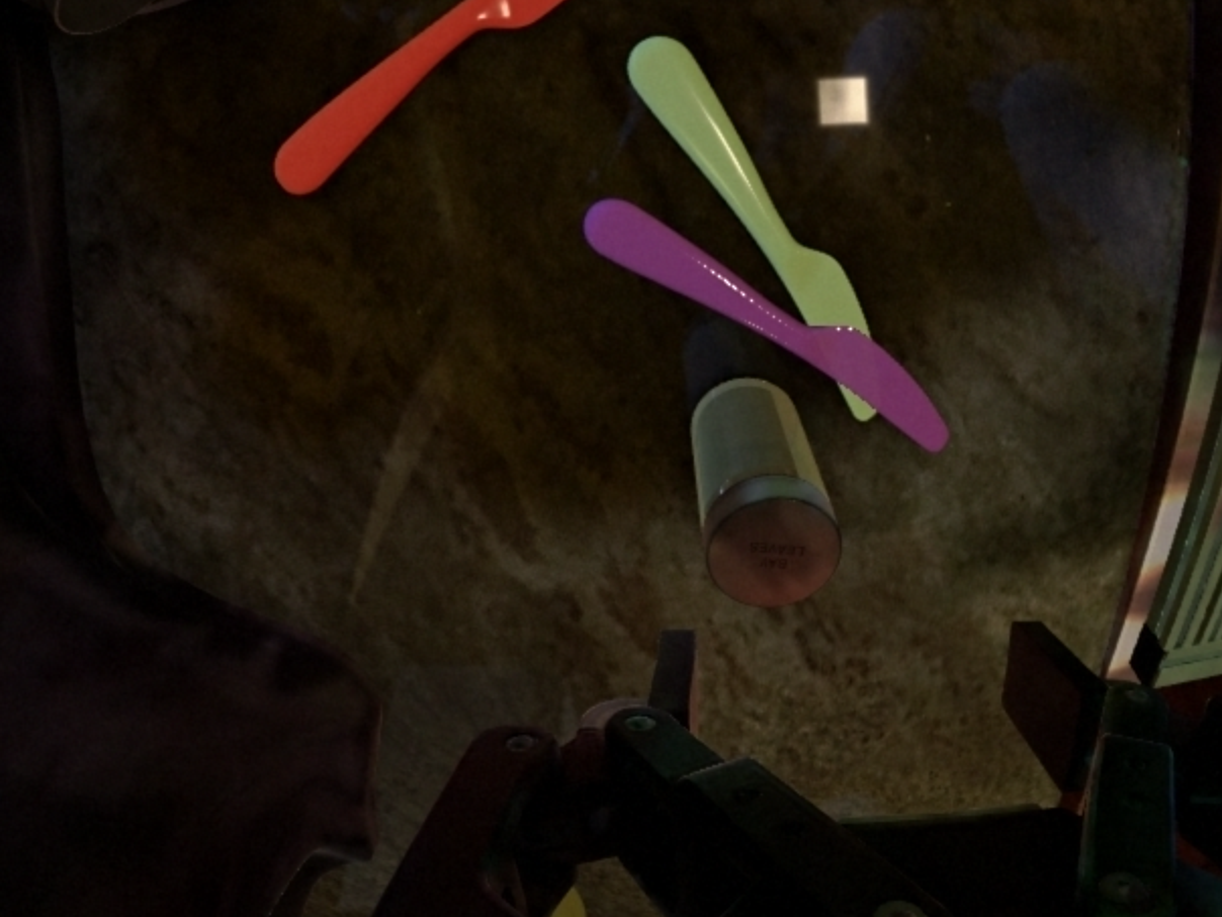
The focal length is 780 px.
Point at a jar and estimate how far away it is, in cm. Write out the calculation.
Position in the image: (729, 438)
Edge pixels: (694, 457), (804, 434)
Apparent size = √((804 − 694)² + (457 − 434)²) = 112 px
Real size ≈ 4.1 cm
Depth = focal length × real size / apparent size = 780 × 4.1 / 112 = 28.6 cm
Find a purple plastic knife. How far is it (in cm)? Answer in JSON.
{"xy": [903, 397], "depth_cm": 30.5}
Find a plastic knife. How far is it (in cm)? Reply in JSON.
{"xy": [308, 148], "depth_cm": 22.1}
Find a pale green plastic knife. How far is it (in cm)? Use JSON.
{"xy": [705, 116], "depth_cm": 23.3}
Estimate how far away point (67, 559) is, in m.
0.29
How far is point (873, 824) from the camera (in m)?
0.10
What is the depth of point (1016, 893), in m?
0.08
